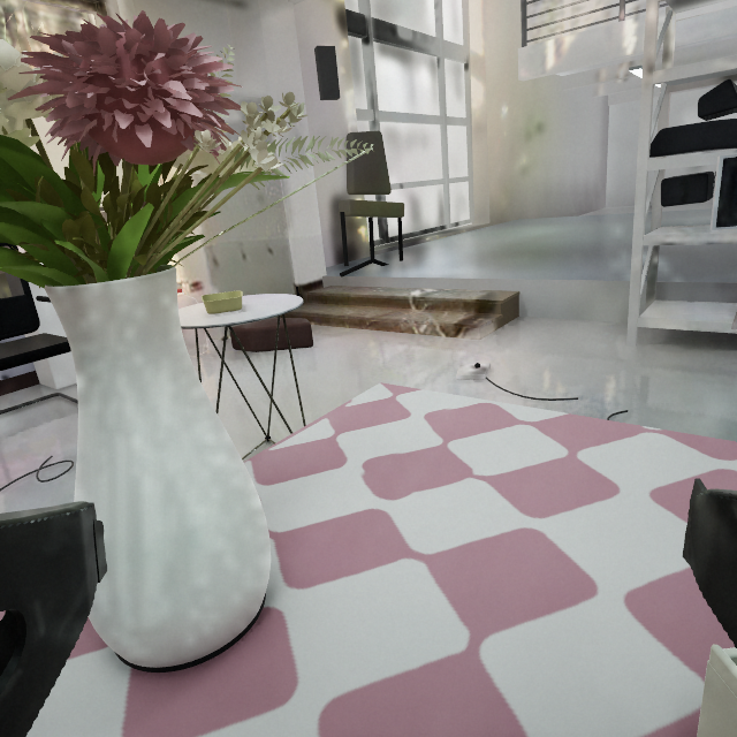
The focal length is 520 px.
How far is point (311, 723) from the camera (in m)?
0.243
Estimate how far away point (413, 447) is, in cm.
49.3
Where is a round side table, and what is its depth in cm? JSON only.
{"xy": [265, 302], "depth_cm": 196.1}
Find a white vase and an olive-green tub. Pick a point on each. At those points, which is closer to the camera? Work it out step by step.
White vase: at (205, 530), depth ≈ 26.0 cm
Olive-green tub: at (218, 304), depth ≈ 181.9 cm
Depths: 26.0 < 181.9
Closer: white vase
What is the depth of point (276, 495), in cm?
43.5
